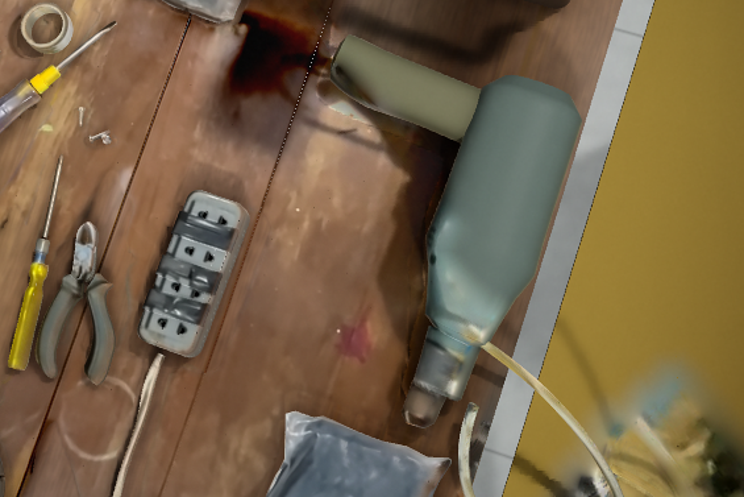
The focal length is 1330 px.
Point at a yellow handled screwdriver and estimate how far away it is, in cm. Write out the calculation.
Pixel: (23, 346)
Edge pixels: (16, 369), (46, 240)
Span in the image = √((46 - 16)² + (369 - 240)²) = 132 px
Real span ≈ 10.5 cm
Depth = focal length · real span / span in the image = 1330 · 10.5 / 132 = 105.8 cm
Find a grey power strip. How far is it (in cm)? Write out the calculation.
Pixel: (207, 273)
Edge pixels: (164, 349), (221, 197)
Span in the image = √((221 - 164)² + (349 - 197)²) = 162 px
Real span ≈ 12.5 cm
Depth = focal length · real span / span in the image = 1330 · 12.5 / 162 = 102.6 cm
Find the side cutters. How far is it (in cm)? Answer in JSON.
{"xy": [70, 282], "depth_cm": 105.3}
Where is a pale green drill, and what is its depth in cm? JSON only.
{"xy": [478, 270], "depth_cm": 96.8}
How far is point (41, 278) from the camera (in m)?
1.066
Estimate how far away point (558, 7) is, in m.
1.054
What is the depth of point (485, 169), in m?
0.982
